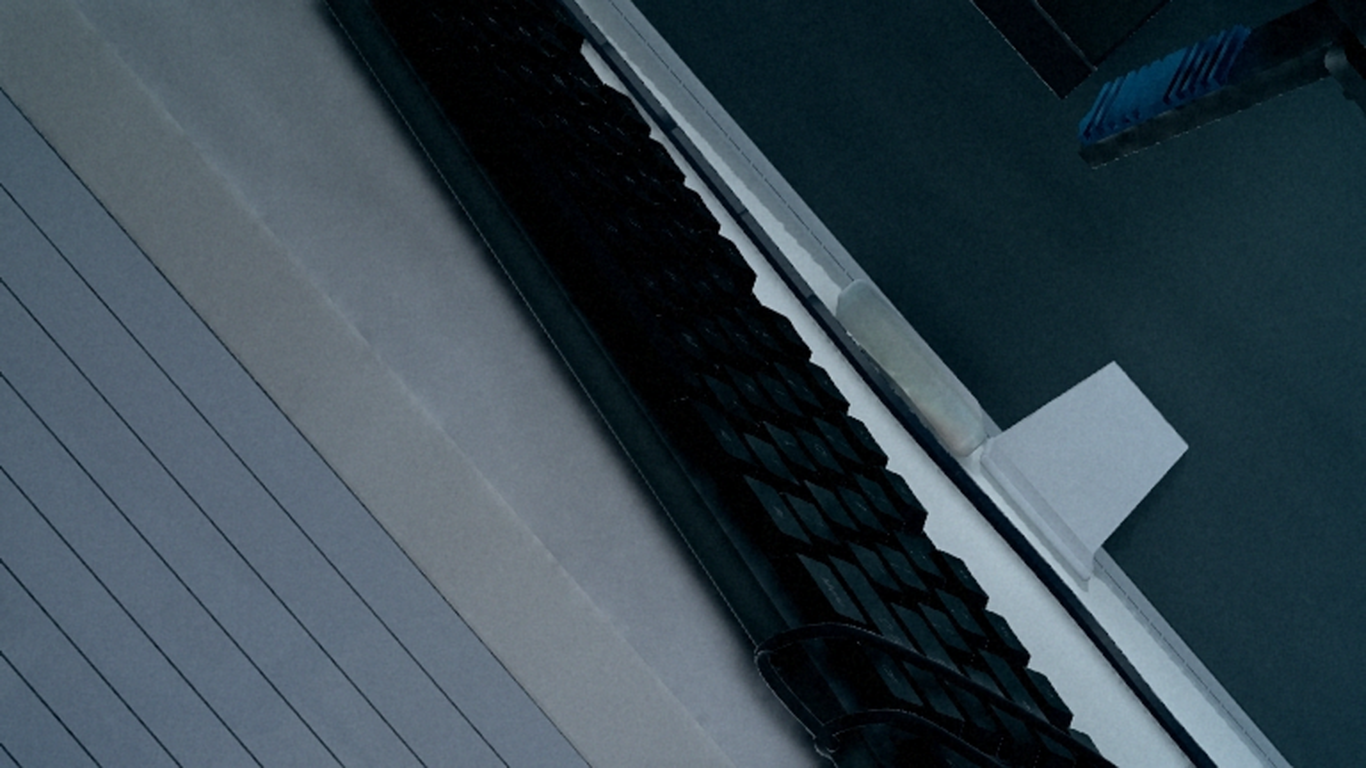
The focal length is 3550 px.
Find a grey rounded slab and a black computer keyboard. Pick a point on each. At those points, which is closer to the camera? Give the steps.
Grey rounded slab: pixel (879, 320), depth ≈ 116.7 cm
Black computer keyboard: pixel (787, 571), depth ≈ 76.8 cm
Comparison: 76.8 < 116.7
Closer: black computer keyboard
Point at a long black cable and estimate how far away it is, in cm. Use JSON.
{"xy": [731, 208], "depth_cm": 114.1}
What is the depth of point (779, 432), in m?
0.83
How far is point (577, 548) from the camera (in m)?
0.69
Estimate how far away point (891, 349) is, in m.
1.17
